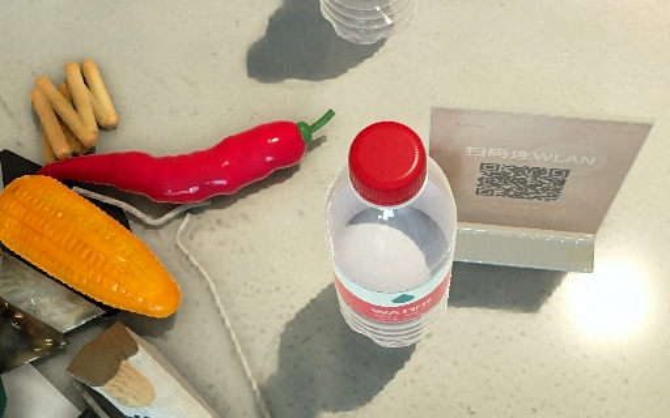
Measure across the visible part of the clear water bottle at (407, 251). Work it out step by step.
Real size ≈ 5.8 cm
Edge pixels: (328, 254), (453, 250)
Size in the image = √((453 − 328)² + (254 − 250)²) = 125 px
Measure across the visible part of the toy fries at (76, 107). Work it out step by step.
Real size ≈ 4.5 cm
Edge pixels: (40, 123), (108, 94)
Size in the image = √((108 − 40)² + (123 − 94)²) = 74 px
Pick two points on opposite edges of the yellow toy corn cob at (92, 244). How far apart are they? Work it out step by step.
Real size ≈ 4.5 cm
Edge pixels: (68, 284), (111, 216)
Size in the image = √((111 − 68)² + (284 − 216)²) = 80 px
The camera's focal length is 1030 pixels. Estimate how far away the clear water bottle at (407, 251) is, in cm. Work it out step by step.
Distance from the camera = focal length × real size / size in the image = 1030 × 5.8 / 125 = 47.8 cm
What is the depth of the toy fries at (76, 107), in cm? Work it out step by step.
Distance from the camera = focal length × real size / size in the image = 1030 × 4.5 / 74 = 62.6 cm
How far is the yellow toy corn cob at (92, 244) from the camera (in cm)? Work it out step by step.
Distance from the camera = focal length × real size / size in the image = 1030 × 4.5 / 80 = 57.9 cm
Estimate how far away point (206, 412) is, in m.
0.560
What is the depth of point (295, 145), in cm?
61.0
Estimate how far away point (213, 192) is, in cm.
61.0
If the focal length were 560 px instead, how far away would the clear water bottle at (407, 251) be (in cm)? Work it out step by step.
Distance from the camera = focal length × real size / size in the image = 560 × 5.8 / 125 = 26.0 cm
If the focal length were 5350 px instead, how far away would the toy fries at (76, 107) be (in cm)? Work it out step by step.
Distance from the camera = focal length × real size / size in the image = 5350 × 4.5 / 74 = 325.3 cm
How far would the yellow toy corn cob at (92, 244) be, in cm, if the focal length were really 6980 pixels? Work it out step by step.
Distance from the camera = focal length × real size / size in the image = 6980 × 4.5 / 80 = 392.6 cm
